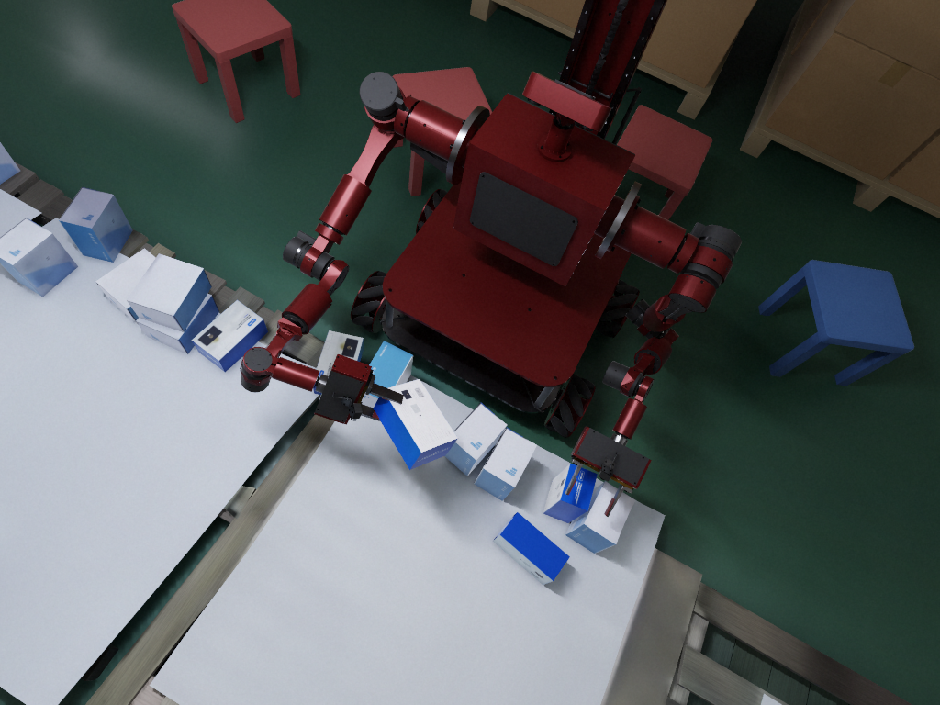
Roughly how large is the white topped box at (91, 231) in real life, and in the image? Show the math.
Real size ≈ 18.8 cm
Opposite edges: (79, 250), (115, 197)
Apparent size = √((115 - 79)² + (250 - 197)²) = 64 px
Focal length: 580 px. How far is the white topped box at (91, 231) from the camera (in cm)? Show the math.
Depth = focal length · real size / apparent size = 580 · 18.8 / 64 = 170.4 cm
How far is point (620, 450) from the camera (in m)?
1.317
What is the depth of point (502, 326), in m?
1.482
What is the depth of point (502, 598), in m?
1.423
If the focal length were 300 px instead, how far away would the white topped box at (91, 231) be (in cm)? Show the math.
Depth = focal length · real size / apparent size = 300 · 18.8 / 64 = 88.1 cm
